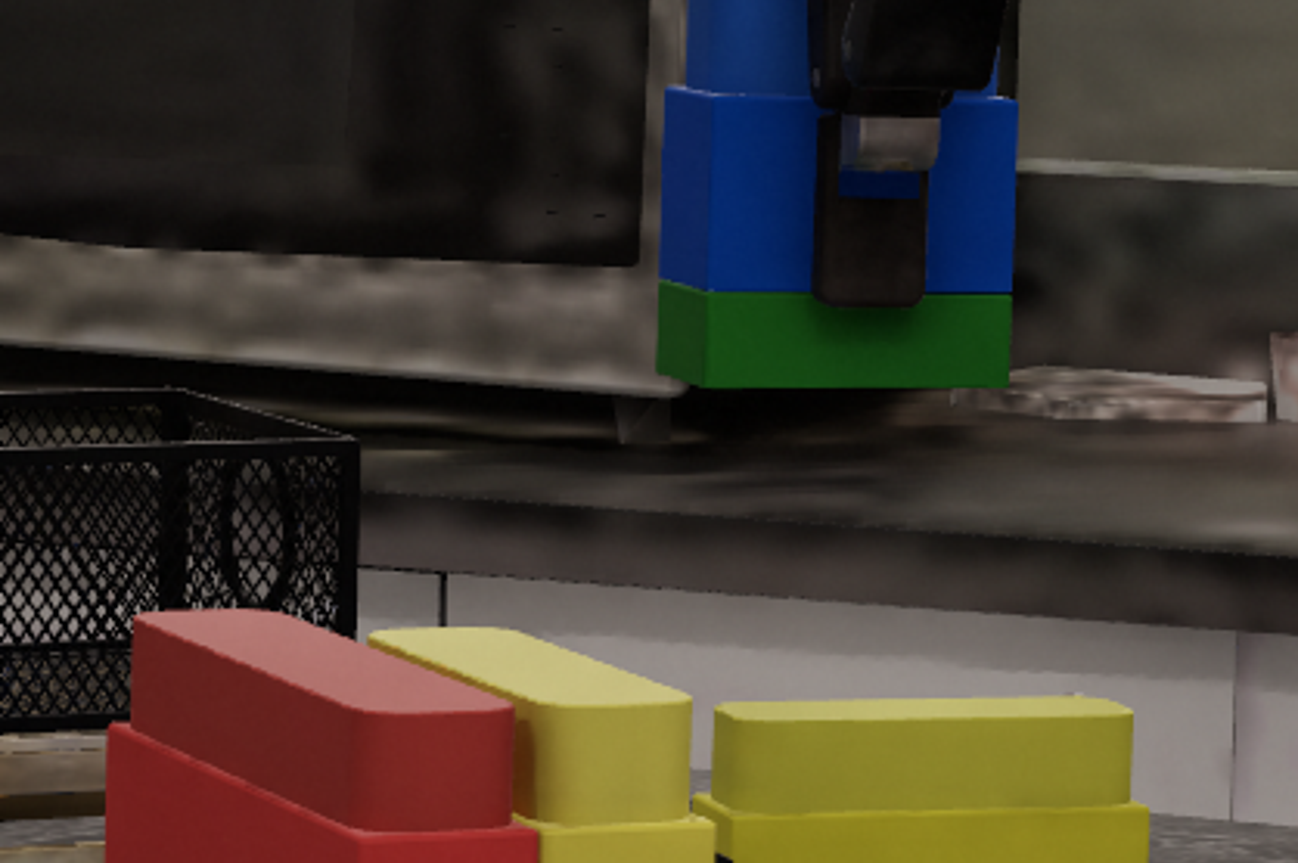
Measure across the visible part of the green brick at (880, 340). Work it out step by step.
Physical size ≈ 6.9 cm
Edge pixels: (658, 332), (1008, 345)
Size in the image = sqrt((1008 - 658)^2 + (345 - 332)^2) = 350 px
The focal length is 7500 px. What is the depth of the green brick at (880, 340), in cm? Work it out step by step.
Depth = focal length * physical size / size in the image = 7500 * 6.9 / 350 = 147.9 cm
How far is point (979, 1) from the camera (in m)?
1.429
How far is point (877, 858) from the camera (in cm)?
161.9
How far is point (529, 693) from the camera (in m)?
1.248
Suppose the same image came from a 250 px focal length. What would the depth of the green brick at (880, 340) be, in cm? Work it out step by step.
Depth = focal length * physical size / size in the image = 250 * 6.9 / 350 = 4.9 cm
